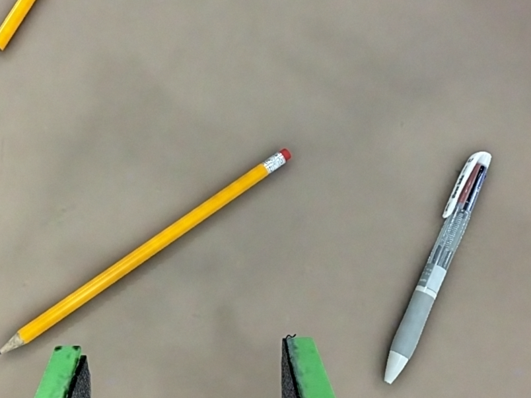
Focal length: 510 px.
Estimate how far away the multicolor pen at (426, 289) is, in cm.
29.0
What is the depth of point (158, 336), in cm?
26.0
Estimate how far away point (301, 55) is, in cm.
30.2
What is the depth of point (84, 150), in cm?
27.5
